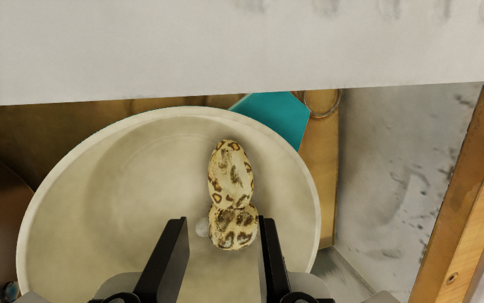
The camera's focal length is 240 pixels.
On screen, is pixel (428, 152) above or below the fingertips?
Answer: In the camera image, pixel (428, 152) is above the fingertips.
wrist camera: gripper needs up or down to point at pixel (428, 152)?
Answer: Go up to aim at pixel (428, 152).
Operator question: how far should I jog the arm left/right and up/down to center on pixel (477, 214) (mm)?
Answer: 118 mm right and 7 mm up, then it's aligned.
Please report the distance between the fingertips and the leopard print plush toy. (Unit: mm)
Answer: Something like 32 mm.
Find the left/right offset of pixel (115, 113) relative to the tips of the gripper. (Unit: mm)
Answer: About 64 mm left, I think.
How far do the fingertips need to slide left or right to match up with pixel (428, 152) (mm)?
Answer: Approximately 105 mm right.
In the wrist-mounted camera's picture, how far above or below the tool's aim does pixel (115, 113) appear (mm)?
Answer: You need 47 mm up.
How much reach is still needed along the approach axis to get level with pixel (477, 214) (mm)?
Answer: Still 5 mm.
